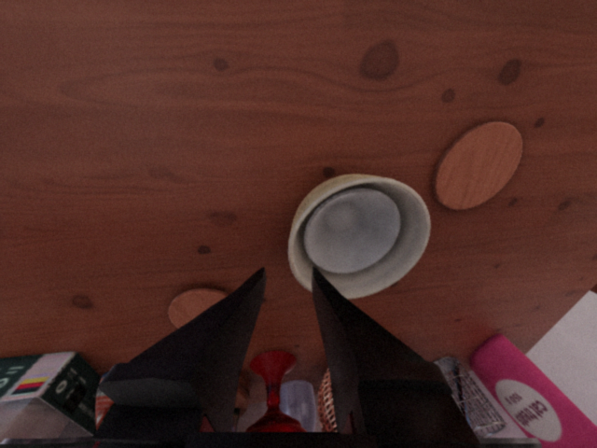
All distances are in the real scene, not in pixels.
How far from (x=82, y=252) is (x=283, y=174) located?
22.1 centimetres

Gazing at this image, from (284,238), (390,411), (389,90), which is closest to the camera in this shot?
(390,411)

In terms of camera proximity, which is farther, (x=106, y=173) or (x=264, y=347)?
(x=264, y=347)

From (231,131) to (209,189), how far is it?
57 mm

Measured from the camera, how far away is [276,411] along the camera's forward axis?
271mm

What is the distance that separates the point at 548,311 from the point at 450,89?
1.558 ft

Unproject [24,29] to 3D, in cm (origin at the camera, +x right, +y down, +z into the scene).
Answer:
(-17.1, -12.2, 12.1)

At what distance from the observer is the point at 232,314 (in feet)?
0.26

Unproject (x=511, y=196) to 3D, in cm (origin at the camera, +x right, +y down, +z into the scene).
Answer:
(24.7, -3.2, 22.5)

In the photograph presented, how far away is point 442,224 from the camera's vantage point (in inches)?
9.19

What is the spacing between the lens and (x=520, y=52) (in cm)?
15.7

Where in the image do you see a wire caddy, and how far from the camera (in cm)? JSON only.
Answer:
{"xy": [443, 362], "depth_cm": 40.5}

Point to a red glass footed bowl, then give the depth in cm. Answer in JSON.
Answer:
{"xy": [268, 369], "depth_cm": 31.3}

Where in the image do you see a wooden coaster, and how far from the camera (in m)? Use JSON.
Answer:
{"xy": [465, 161], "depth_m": 0.191}

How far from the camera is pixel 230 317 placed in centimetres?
7.9

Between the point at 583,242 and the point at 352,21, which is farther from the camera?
the point at 583,242

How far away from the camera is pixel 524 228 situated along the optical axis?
251mm

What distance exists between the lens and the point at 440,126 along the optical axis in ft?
0.58

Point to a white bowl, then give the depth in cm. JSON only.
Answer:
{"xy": [367, 228], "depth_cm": 20.1}

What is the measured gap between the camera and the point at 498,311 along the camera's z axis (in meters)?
0.34

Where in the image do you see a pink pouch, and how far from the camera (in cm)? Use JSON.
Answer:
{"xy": [546, 417], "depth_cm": 30.4}

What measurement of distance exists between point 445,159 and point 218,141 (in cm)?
21.1
